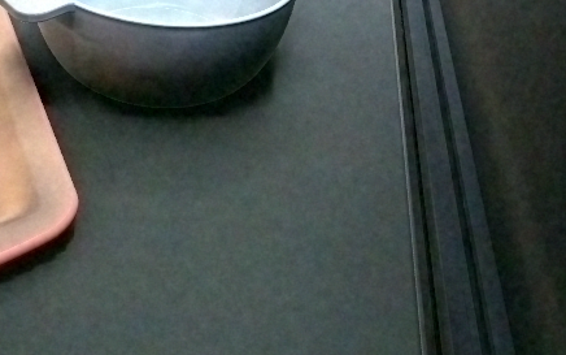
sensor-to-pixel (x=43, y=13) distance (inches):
9.6
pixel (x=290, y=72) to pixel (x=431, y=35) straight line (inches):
3.2
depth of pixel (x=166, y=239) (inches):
9.6
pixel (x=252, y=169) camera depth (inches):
11.0
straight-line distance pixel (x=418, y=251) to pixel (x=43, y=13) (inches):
6.5
